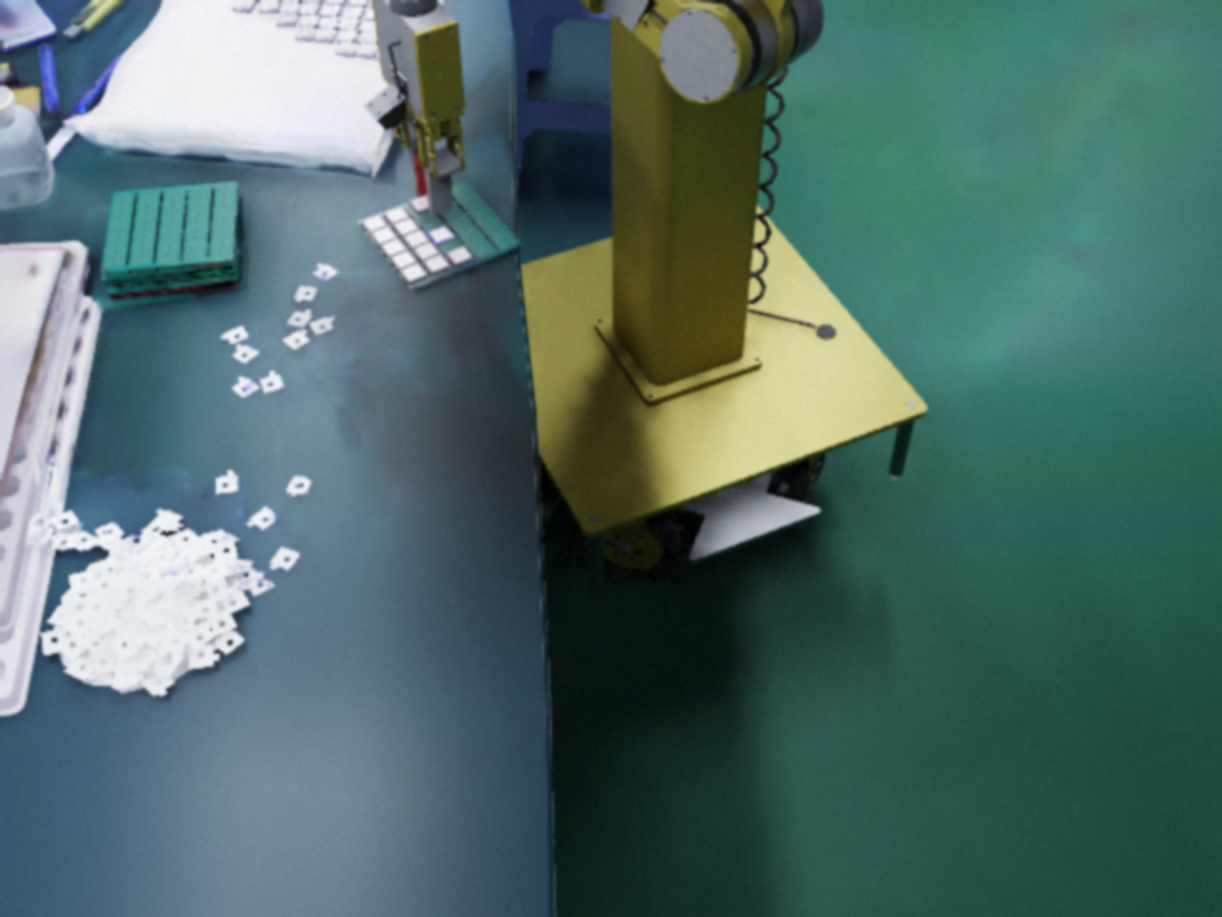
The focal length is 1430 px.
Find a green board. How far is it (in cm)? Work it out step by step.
Location: (224, 207)
Edges: (107, 232), (234, 221)
Size in pixels = √((234 − 107)² + (232 − 221)²) = 127 px
True size ≈ 11.8 cm
Depth = focal length × true size / size in pixels = 1430 × 11.8 / 127 = 132.9 cm
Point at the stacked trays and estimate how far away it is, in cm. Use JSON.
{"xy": [86, 323], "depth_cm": 129.3}
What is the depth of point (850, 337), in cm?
198.8
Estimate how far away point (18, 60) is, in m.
1.598
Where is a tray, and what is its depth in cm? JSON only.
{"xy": [58, 360], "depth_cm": 124.5}
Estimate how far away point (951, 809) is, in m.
1.825
